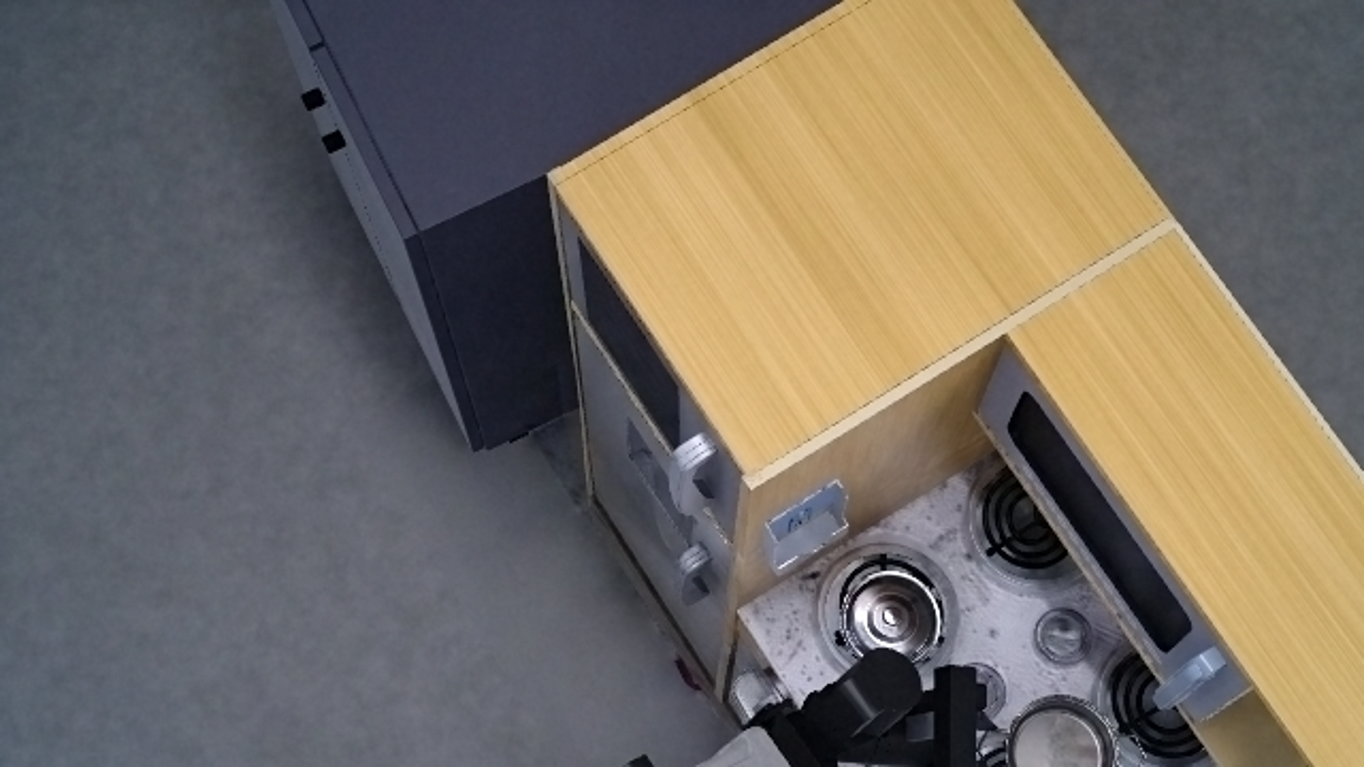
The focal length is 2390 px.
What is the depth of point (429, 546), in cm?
283.3
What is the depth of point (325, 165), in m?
2.974
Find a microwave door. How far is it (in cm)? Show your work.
Pixel: (1113, 548)
Edge pixels: (986, 388), (1215, 711)
Size in pixels = sqrt((1215 - 986)^2 + (711 - 388)^2) = 396 px
Real size: about 30.9 cm
Distance = focal length * real size / size in pixels = 2390 * 30.9 / 396 = 186.5 cm
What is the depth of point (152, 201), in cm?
296.0
